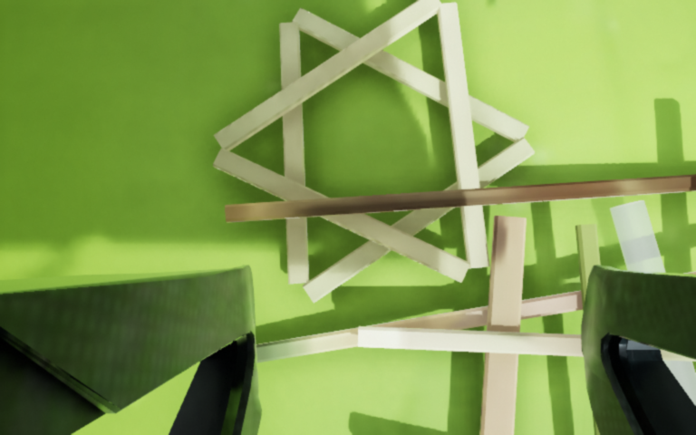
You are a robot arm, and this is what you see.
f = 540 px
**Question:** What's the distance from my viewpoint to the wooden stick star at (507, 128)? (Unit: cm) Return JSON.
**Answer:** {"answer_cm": 12.8}

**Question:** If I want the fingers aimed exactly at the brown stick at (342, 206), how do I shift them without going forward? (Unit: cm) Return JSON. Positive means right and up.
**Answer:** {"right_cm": -1.2, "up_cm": 0.5}

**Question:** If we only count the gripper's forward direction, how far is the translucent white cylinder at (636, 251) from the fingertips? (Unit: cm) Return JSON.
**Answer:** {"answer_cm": 3.7}

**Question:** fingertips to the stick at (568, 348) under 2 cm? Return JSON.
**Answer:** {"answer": false}

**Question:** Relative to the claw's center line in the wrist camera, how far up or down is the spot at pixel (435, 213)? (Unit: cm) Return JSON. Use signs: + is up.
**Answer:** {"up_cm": 0.2}

